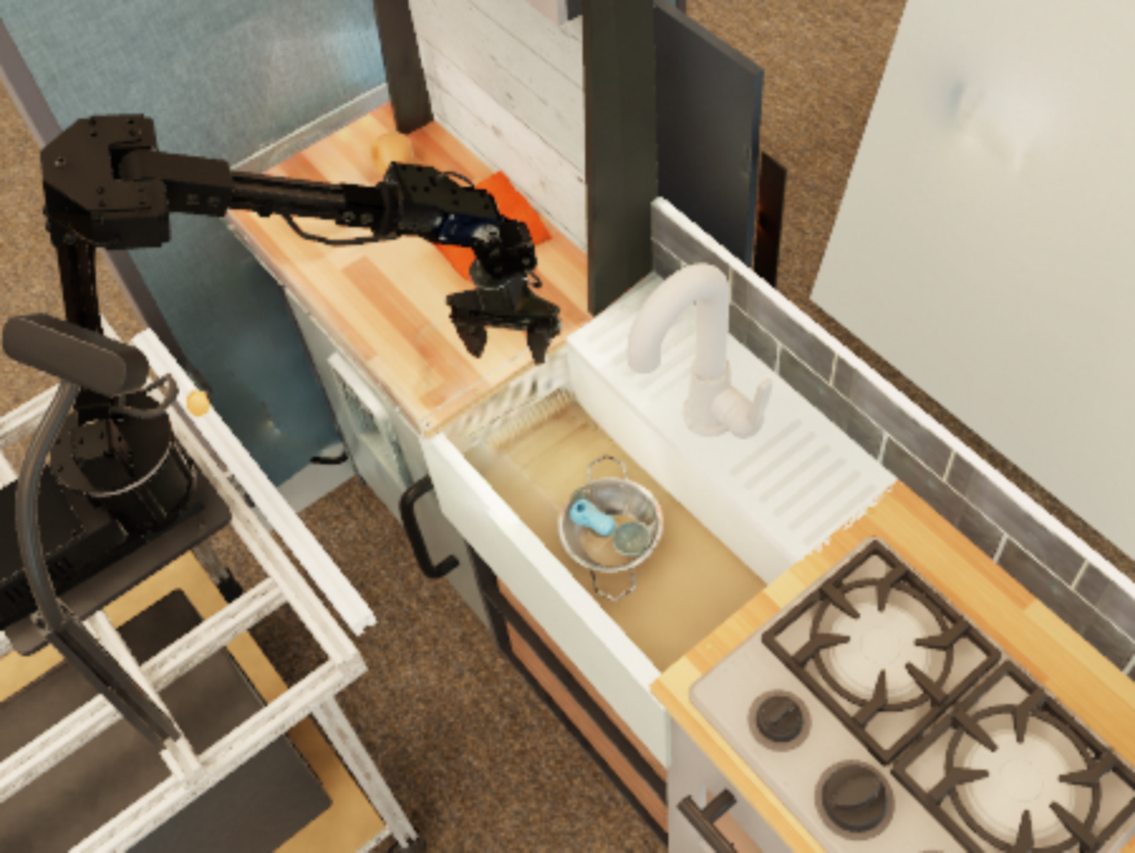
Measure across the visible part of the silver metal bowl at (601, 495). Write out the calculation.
Actual span ≈ 9.7 cm
Edges: (562, 504), (653, 550)
Span in the image = √((653 - 562)² + (550 - 504)²) = 102 px
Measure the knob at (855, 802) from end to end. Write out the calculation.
Actual span ≈ 4.7 cm
Edges: (855, 765), (855, 832)
Span in the image = 832 - 765 = 67 px
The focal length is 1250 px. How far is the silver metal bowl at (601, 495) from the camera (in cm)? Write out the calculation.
Distance = focal length × actual span / span in the image = 1250 × 9.7 / 102 = 118.9 cm
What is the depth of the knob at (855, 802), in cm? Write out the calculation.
Distance = focal length × actual span / span in the image = 1250 × 4.7 / 67 = 87.7 cm
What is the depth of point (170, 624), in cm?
113.6
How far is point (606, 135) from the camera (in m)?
1.042
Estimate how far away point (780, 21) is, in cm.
227.0
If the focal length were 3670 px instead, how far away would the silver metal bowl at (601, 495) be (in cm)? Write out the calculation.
Distance = focal length × actual span / span in the image = 3670 × 9.7 / 102 = 349.0 cm
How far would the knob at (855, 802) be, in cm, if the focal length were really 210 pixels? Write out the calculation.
Distance = focal length × actual span / span in the image = 210 × 4.7 / 67 = 14.7 cm
